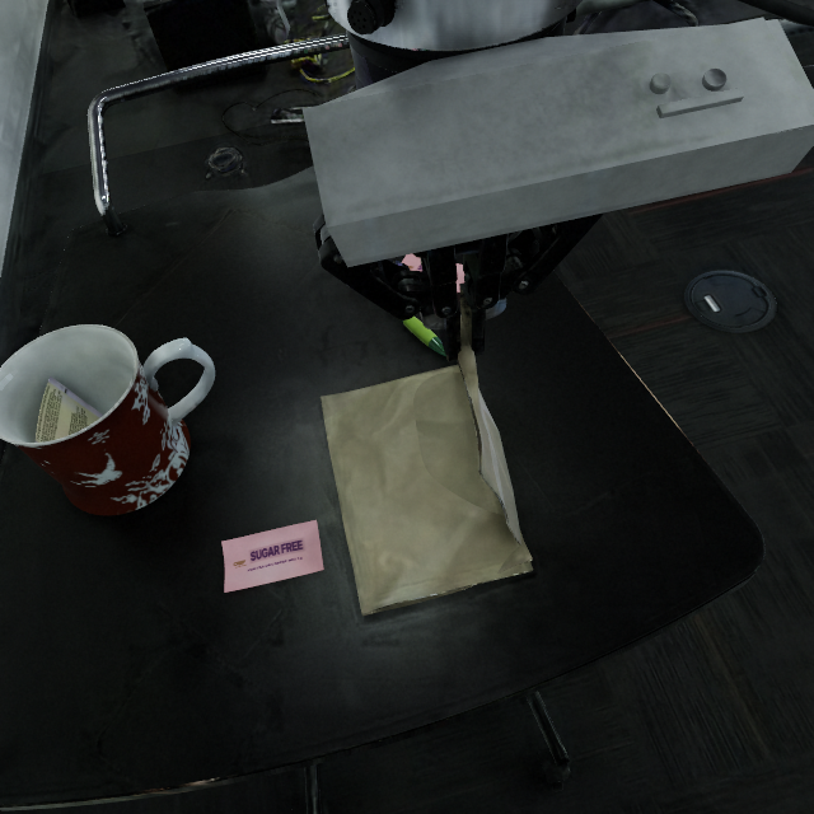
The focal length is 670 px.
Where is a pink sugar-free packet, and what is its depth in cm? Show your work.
Pixel: (260, 566)
Edge pixels: (225, 566), (320, 544)
Size in the image = √((320 − 225)² + (566 − 544)²) = 98 px
Actual size ≈ 6.1 cm
Depth = focal length × actual size / size in the image = 670 × 6.1 / 98 = 41.7 cm
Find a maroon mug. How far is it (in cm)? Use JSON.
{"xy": [121, 445], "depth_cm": 40.9}
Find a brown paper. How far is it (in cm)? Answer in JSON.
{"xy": [487, 454], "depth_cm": 35.4}
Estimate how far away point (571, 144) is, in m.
0.169
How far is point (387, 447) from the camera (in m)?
0.457
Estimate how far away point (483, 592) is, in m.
0.397
